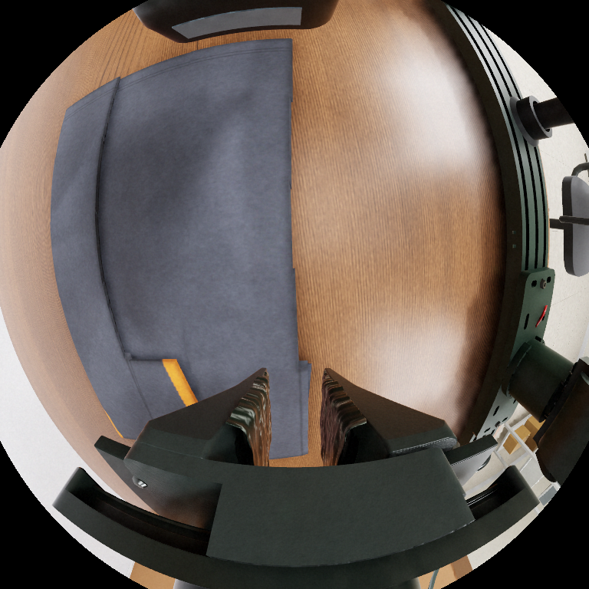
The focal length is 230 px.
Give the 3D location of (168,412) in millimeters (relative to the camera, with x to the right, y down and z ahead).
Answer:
(-123, 115, 177)

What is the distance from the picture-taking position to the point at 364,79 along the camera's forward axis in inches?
4.39

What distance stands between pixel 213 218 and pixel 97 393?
9.69 inches

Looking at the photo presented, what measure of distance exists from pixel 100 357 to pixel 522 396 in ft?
1.329

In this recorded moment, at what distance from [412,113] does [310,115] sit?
0.269 feet

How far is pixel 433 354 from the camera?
0.570ft

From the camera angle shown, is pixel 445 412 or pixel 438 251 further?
pixel 445 412

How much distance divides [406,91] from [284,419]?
29.6 cm

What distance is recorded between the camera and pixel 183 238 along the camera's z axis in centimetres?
14.0

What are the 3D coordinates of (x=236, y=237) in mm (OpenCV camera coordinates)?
(-38, -37, 140)

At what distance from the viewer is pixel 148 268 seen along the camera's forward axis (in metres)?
0.144

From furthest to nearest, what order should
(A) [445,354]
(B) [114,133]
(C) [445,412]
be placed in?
1. (C) [445,412]
2. (A) [445,354]
3. (B) [114,133]

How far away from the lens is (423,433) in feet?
0.123

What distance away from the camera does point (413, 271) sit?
0.502 ft

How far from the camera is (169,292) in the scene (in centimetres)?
14.9

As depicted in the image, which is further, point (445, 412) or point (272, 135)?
point (445, 412)

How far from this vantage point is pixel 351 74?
0.110 m
